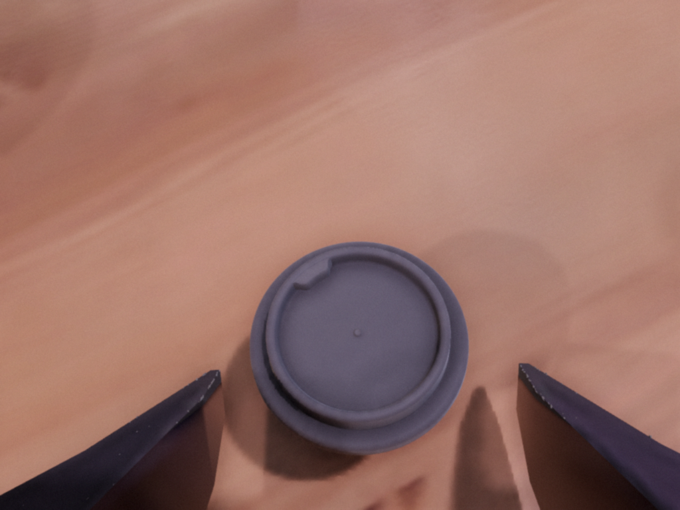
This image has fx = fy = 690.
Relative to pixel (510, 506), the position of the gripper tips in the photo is higher.
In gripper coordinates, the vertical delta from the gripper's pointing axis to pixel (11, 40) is 0.061 metres up.
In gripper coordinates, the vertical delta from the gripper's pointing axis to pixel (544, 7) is 0.070 metres up.
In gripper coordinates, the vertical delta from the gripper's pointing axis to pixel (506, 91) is 0.049 metres up.
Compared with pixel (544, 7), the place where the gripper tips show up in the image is lower.
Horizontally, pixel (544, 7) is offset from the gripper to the right.
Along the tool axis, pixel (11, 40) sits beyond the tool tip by 0.089 metres.
